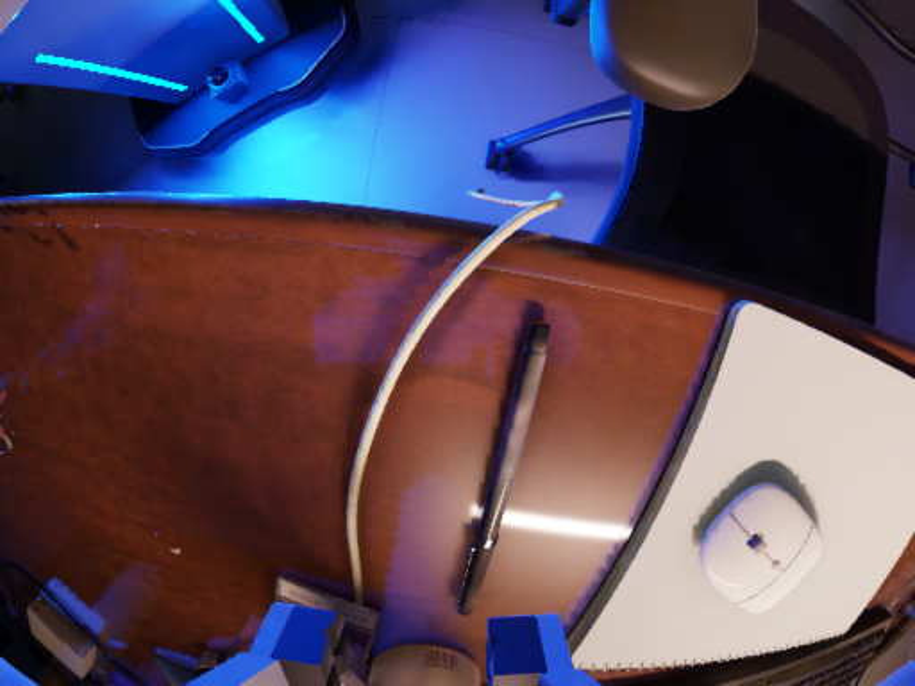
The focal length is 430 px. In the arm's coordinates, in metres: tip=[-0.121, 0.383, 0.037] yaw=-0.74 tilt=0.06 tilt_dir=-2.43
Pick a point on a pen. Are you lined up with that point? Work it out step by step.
Pen: at (520, 417)
Going straight down, the gripper lands at: (435, 441)
Offset right in the image ≈ 0.032 m
Offset up in the image ≈ 0.014 m
Image right, in the arm's axes = (cos(yaw), sin(yaw)) = (cos(-0.74), sin(-0.74)) = (0.738, -0.674)
Image up, in the arm's axes = (-sin(yaw), cos(yaw)) = (0.674, 0.738)
Move = offset right * image right + offset up * image up = 0.032 * (0.738, -0.674) + 0.014 * (0.674, 0.738) = (0.033, -0.011) m
Target = tip + move = (-0.121, 0.383) + (0.033, -0.011) = (-0.088, 0.372) m
Distance to move = sqrt(0.033^2 + (-0.011)^2) = 0.035 m
Lined up (within 0.02 m)? 0.035 >= 0.02, so no
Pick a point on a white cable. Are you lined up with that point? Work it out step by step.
White cable: at (424, 317)
Going straight down, the gripper lands at: (435, 441)
Offset right in the image ≈ -0.002 m
Offset up in the image ≈ 0.052 m
Image right, in the arm's axes = (cos(yaw), sin(yaw)) = (cos(-0.74), sin(-0.74)) = (0.738, -0.674)
Image up, in the arm's axes = (-sin(yaw), cos(yaw)) = (0.674, 0.738)
Move = offset right * image right + offset up * image up = -0.002 * (0.738, -0.674) + 0.052 * (0.674, 0.738) = (0.034, 0.040) m
Target = tip + move = (-0.121, 0.383) + (0.034, 0.040) = (-0.087, 0.423) m
Distance to move = sqrt(0.034^2 + 0.040^2) = 0.052 m
Lined up (within 0.02 m)? 0.052 >= 0.02, so no
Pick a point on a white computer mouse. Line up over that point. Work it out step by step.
White computer mouse: at (740, 558)
Going straight down, the gripper lands at: (435, 441)
Offset right in the image ≈ 0.140 m
Offset up in the image ≈ -0.056 m
Image right, in the arm's axes = (cos(yaw), sin(yaw)) = (cos(-0.74), sin(-0.74)) = (0.738, -0.674)
Image up, in the arm's axes = (-sin(yaw), cos(yaw)) = (0.674, 0.738)
Move = offset right * image right + offset up * image up = 0.140 * (0.738, -0.674) + (-0.056) * (0.674, 0.738) = (0.066, -0.136) m
Target = tip + move = (-0.121, 0.383) + (0.066, -0.136) = (-0.055, 0.247) m
Distance to move = sqrt(0.066^2 + (-0.136)^2) = 0.151 m
Lined up to begin with (within 0.02 m)? 0.151 >= 0.02, so no
